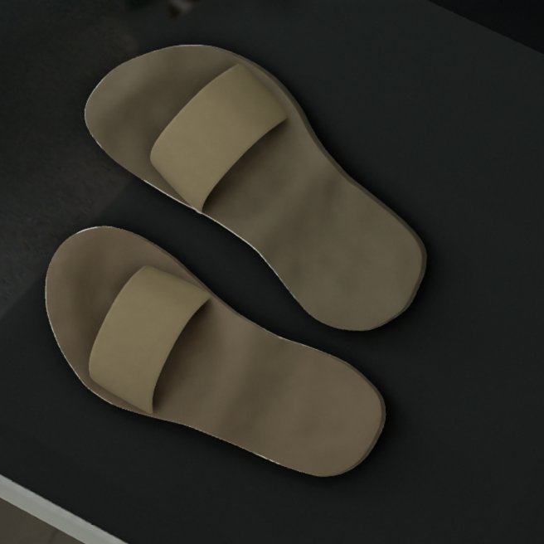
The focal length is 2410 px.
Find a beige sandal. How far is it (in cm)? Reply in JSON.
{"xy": [219, 377], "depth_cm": 164.5}
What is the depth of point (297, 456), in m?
1.64
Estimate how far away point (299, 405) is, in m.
1.64
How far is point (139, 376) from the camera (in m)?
1.65
